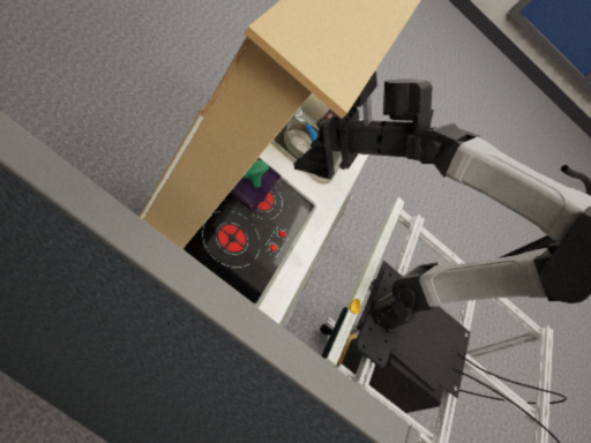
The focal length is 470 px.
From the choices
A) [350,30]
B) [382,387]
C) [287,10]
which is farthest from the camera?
[382,387]

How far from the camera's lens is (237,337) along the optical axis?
48.7cm

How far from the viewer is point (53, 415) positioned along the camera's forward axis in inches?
43.87

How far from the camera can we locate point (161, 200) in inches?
25.83

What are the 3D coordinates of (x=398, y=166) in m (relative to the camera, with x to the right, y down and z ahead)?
(0.498, -0.264, 2.271)

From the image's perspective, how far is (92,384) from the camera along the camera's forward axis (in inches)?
33.27

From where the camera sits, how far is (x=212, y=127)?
525 mm

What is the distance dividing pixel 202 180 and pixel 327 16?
243mm

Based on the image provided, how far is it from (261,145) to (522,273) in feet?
1.376

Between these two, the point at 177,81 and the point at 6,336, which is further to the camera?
the point at 177,81

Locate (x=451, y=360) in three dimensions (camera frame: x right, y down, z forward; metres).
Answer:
(0.317, 0.282, 0.956)

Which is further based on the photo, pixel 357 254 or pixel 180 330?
pixel 357 254

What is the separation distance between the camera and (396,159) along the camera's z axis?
2.287 metres

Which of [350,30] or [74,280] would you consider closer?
[350,30]

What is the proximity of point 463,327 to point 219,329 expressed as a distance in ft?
2.284

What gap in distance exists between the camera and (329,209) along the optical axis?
977mm

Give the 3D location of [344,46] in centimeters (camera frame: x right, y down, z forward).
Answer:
(4.9, -17.4, 46.9)

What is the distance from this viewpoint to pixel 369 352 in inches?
33.55

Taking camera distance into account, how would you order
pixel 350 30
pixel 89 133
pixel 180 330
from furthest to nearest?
pixel 89 133
pixel 180 330
pixel 350 30

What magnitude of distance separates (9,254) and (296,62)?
1.445ft

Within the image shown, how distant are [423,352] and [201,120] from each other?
2.136 ft

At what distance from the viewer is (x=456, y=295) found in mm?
757

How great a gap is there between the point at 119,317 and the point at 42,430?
724 millimetres
